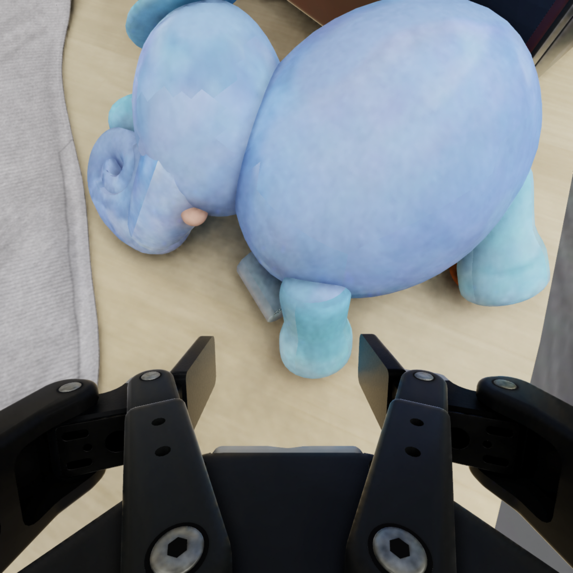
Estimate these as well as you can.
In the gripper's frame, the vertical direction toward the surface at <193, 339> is down.
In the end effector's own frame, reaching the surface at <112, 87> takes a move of 15.1 centimeters to the left, 17.6 centimeters up and 16.6 centimeters forward.
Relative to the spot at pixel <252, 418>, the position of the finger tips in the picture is higher.
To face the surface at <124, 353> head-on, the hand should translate 10.7 centimeters to the left and 2.6 centimeters down.
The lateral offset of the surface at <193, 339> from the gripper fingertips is 6.2 centimeters to the left.
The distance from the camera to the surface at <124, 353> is 20.5 centimeters.
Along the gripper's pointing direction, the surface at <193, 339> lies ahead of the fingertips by 6.7 centimeters.
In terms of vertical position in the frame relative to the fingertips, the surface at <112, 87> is further up.
